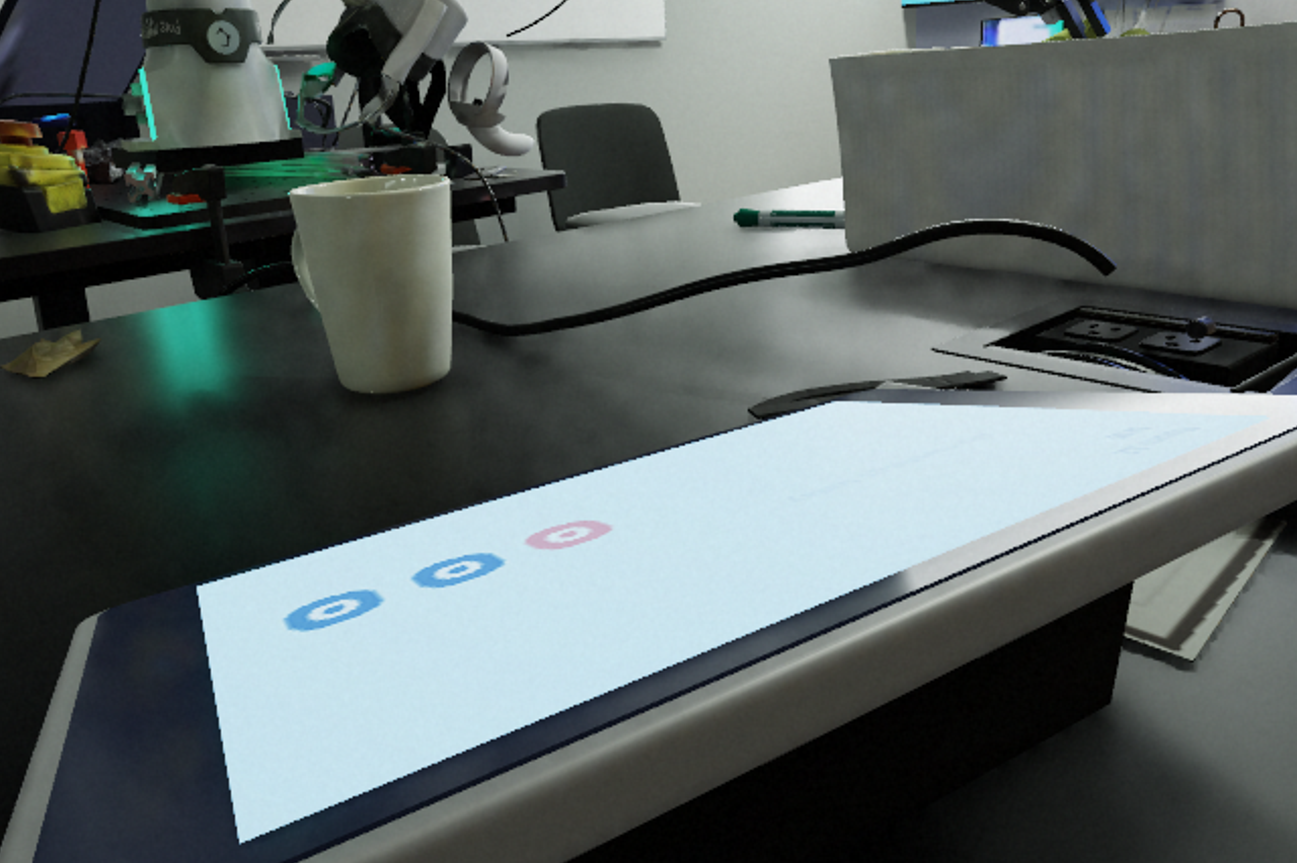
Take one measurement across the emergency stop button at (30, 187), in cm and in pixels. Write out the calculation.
True size ≈ 11.0 cm
Endpoints: (8, 119), (45, 232)
Size in pixels = √((45 − 8)² + (232 − 119)²) = 119 px
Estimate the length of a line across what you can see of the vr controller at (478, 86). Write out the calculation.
True size ≈ 14.0 cm
Endpoints: (465, 46), (501, 155)
Size in pixels = √((501 − 465)² + (155 − 46)²) = 115 px
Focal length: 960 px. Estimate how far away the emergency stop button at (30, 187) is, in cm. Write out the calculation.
Depth = focal length × true size ÷ size in pixels = 960 × 11.0 ÷ 119 = 88.7 cm
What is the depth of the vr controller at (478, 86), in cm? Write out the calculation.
Depth = focal length × true size ÷ size in pixels = 960 × 14.0 ÷ 115 = 116.9 cm
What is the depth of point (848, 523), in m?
0.195
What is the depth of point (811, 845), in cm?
19.2
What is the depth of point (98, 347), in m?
0.647
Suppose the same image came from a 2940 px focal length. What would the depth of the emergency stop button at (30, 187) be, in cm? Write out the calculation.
Depth = focal length × true size ÷ size in pixels = 2940 × 11.0 ÷ 119 = 271.8 cm
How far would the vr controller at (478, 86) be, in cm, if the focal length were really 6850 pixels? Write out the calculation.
Depth = focal length × true size ÷ size in pixels = 6850 × 14.0 ÷ 115 = 833.9 cm
